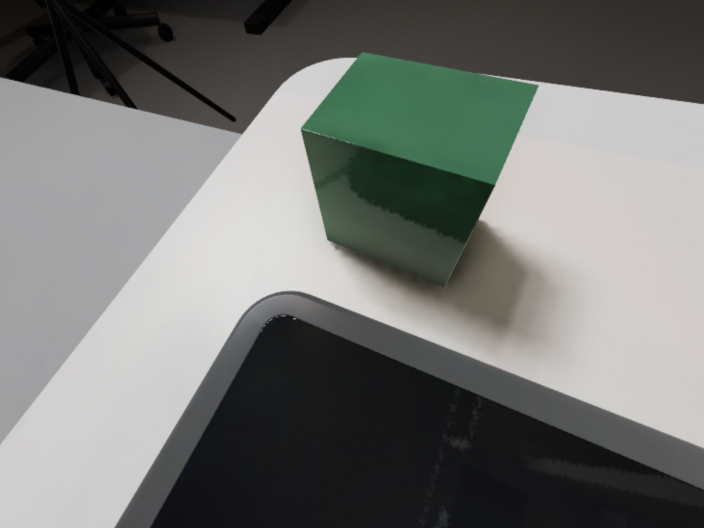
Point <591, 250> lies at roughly 9 cm from the camera.
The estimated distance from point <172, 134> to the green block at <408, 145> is 34 cm.
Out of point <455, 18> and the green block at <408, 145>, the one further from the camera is point <455, 18>.
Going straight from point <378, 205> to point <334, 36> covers 143 cm.
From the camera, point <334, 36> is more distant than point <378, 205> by 116 cm.
